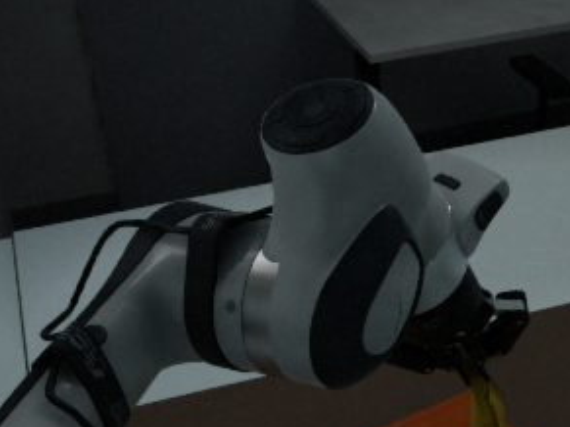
depth from camera for the surface at (414, 288)
1) 38.0 cm
2) 14.3 cm
3) 61.9 cm
4) 23.3 cm
=> 3
depth from camera for the surface at (455, 388)
1) 253.0 cm
2) 153.3 cm
=> 2
depth from camera for the surface at (87, 353)
1) 39.9 cm
2) 57.4 cm
=> 2
depth from camera for the surface at (447, 192)
1) 71.5 cm
2) 38.4 cm
=> 1
depth from camera for the surface at (165, 269)
1) 89.7 cm
2) 128.6 cm
3) 62.5 cm
=> 3
depth from camera for the surface at (75, 361)
1) 56.7 cm
2) 123.8 cm
=> 1
